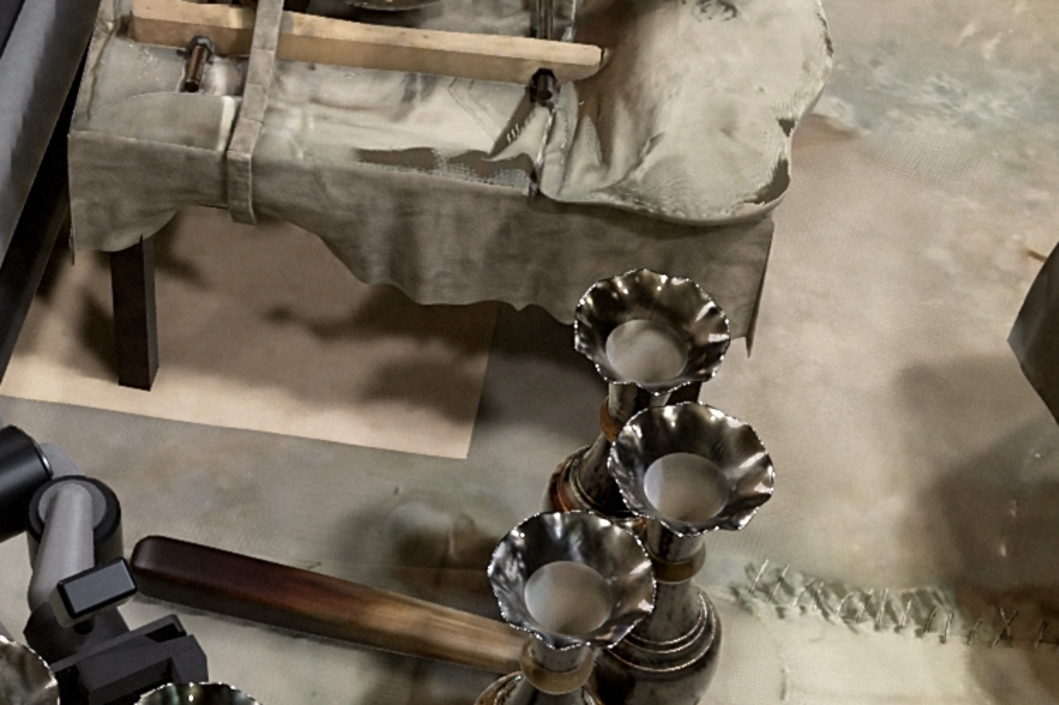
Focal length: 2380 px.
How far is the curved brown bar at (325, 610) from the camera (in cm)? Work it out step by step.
True span ≈ 4.3 cm
Edges: (319, 637), (334, 577)
Span in the image = sqrt((334 - 319)^2 + (637 - 577)^2) = 62 px
Depth = focal length * true span / span in the image = 2380 * 4.3 / 62 = 165.1 cm
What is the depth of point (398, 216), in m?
1.60
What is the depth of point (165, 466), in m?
1.77
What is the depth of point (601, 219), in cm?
158.1
